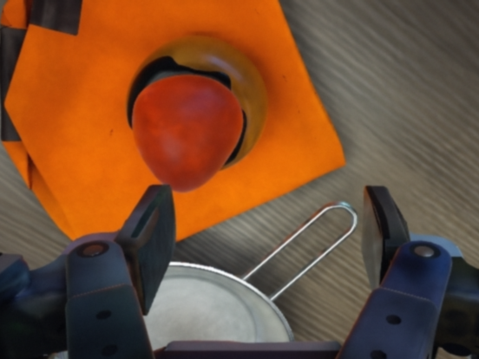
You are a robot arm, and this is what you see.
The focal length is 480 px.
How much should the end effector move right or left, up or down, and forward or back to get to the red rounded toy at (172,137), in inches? 1.3 in to the left, 0.7 in up and 0.7 in forward
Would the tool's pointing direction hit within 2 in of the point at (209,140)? yes
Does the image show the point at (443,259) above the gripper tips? no
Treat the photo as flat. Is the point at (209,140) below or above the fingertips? above
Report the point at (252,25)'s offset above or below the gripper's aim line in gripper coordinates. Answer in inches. 1.9 in up
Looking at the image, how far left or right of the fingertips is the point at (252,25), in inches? 0.4 in to the left
